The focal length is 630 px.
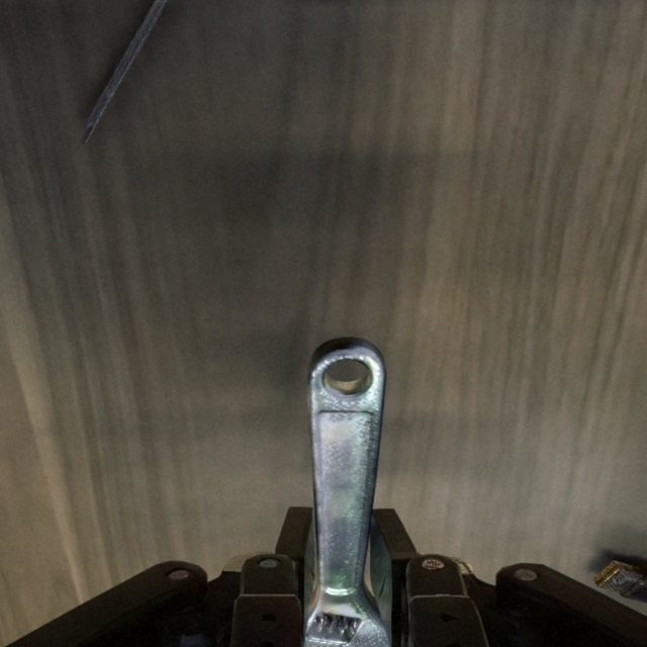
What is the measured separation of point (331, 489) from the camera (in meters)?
0.164

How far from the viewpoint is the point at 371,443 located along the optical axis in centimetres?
15.3

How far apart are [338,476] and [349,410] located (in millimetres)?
24

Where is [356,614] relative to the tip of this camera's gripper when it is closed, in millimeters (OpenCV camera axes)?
(5, 29, 18)

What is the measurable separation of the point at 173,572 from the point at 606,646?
83 mm

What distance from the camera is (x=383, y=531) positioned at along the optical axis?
16.1 centimetres

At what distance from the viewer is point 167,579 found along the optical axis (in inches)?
5.01

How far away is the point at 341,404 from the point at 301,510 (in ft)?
0.149

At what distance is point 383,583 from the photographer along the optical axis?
157 mm

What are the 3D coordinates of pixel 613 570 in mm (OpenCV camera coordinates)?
(123, 105, 268)

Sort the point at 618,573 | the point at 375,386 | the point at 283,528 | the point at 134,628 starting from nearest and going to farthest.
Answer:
the point at 134,628, the point at 375,386, the point at 283,528, the point at 618,573

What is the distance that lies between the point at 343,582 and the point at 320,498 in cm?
4.0

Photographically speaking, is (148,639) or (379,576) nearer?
(148,639)

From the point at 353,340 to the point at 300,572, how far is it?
5.5 centimetres

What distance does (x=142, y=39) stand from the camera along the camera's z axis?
193 millimetres

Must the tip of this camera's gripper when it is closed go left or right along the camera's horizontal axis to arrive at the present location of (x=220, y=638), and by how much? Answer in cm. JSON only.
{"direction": "left", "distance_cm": 2.6}

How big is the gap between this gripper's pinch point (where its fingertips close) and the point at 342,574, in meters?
0.014

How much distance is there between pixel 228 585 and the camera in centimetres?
13.6

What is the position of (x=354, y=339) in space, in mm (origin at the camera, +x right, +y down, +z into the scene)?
(7, 3, 139)

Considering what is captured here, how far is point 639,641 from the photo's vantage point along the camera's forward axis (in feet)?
0.346

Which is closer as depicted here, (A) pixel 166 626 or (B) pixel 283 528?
(A) pixel 166 626

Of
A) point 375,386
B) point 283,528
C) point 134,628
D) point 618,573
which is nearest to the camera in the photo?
point 134,628

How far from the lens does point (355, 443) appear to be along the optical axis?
6.06 inches

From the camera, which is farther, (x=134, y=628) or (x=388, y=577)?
(x=388, y=577)

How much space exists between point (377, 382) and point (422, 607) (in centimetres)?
4.9

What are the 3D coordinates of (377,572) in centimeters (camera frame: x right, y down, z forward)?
(1.4, 6.6, 16.7)

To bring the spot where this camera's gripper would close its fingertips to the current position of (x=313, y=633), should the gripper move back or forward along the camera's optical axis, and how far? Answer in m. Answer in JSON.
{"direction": "forward", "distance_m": 0.025}
